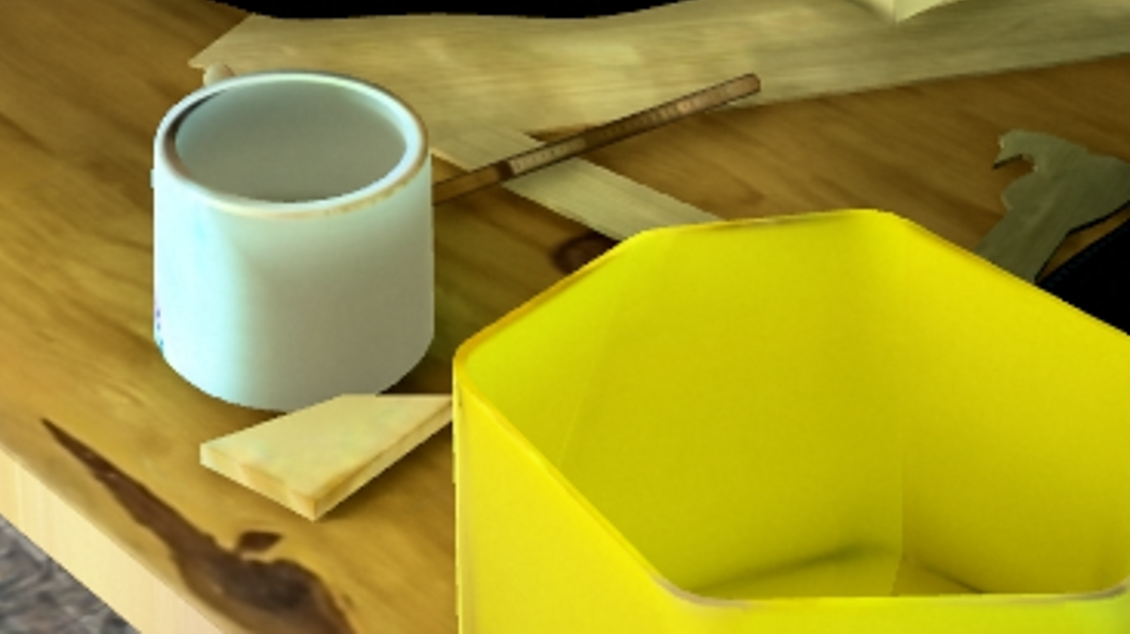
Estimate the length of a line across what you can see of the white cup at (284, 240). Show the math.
Actual size ≈ 9.6 cm
Edge pixels: (154, 240), (433, 240)
Apparent size = 433 − 154 = 279 px
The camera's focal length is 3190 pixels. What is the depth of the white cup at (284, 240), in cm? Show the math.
Distance from the camera = focal length × actual size / apparent size = 3190 × 9.6 / 279 = 109.8 cm
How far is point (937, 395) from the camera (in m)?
0.984
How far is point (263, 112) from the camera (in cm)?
113.9
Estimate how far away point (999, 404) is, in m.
0.964
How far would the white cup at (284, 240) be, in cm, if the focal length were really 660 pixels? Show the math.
Distance from the camera = focal length × actual size / apparent size = 660 × 9.6 / 279 = 22.7 cm
